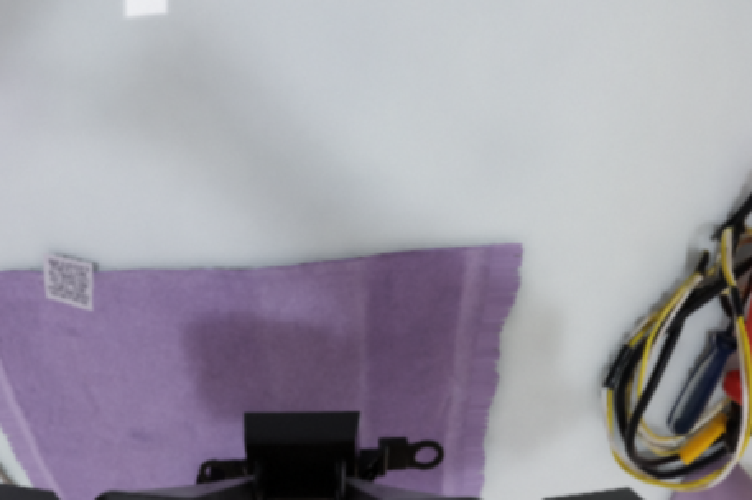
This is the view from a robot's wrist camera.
[request] how far from the blue handled screwdriver at (693,408) are the gripper tips right now
Report lengths in mm. Number only.
[reply] 296
